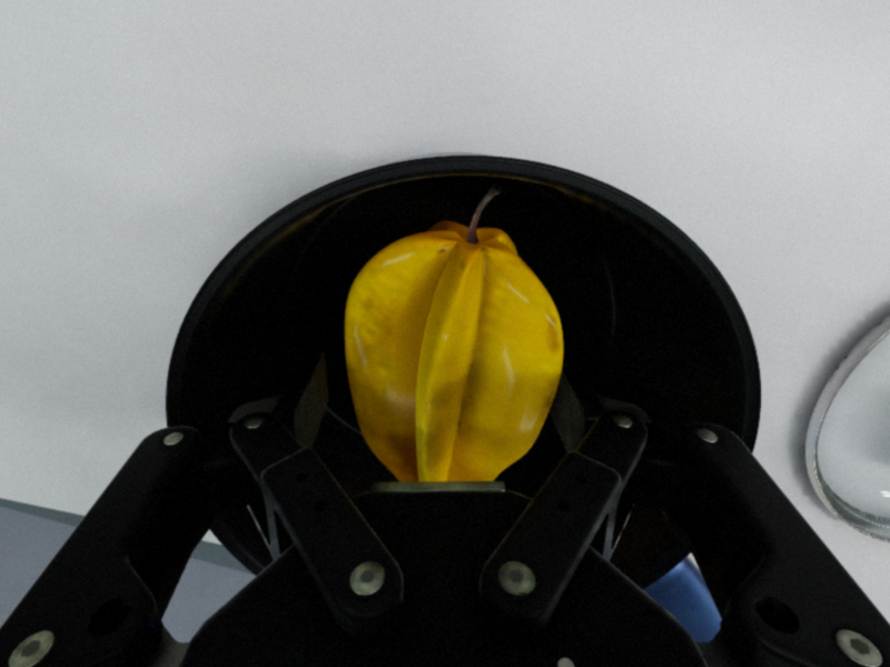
where's the surface at 536,18 from the tool tip, lateral vertical and depth Answer: Right by 3.7 cm, up by 12.2 cm, forward by 4.0 cm
